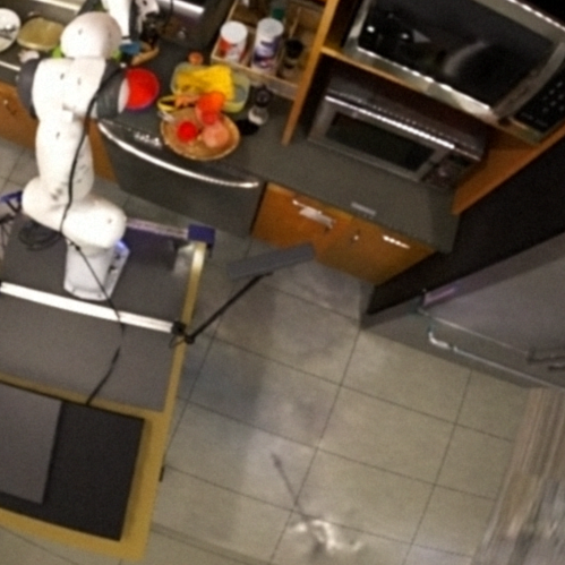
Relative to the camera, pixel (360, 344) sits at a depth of 239 centimeters.
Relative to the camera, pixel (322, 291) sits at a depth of 241 centimeters.
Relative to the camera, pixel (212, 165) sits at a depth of 163 centimeters.
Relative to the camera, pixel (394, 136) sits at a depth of 142 centimeters.
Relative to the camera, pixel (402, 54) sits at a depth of 100 centimeters.
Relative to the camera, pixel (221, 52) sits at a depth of 152 centimeters.
